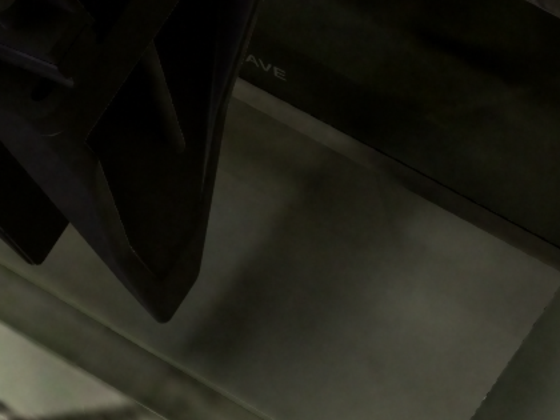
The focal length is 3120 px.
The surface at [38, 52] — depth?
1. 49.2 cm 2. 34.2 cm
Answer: 1
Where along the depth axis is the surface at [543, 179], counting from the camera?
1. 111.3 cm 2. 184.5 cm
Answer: 1
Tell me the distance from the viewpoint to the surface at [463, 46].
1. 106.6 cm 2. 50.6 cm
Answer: 1
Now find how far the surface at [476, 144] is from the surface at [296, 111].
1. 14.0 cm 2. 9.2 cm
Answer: 2
